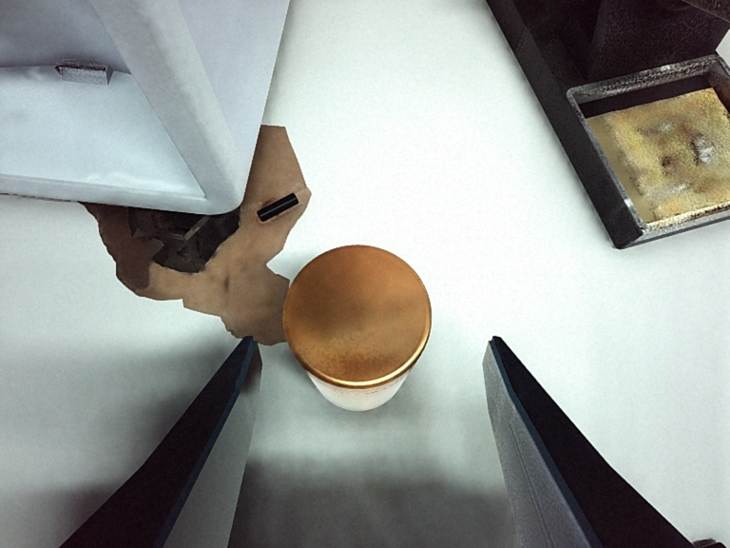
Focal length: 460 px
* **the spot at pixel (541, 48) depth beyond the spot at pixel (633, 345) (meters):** 0.026
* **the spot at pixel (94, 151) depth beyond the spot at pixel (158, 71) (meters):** 0.063
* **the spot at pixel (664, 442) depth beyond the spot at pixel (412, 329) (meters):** 0.053
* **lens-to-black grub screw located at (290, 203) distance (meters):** 0.179
